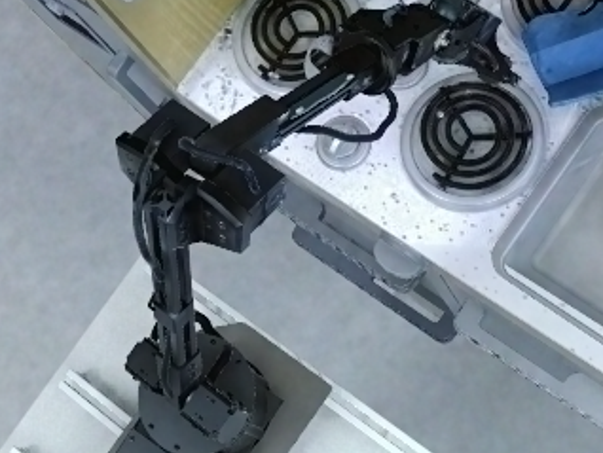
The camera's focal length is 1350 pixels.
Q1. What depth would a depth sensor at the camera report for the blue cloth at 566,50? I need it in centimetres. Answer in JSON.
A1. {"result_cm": 123.7}

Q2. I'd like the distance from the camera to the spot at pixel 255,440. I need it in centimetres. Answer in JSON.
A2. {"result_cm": 115.4}

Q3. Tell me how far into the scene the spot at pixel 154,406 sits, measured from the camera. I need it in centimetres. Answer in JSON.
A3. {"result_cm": 110.8}

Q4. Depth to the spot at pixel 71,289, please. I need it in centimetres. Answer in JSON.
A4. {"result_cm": 198.7}

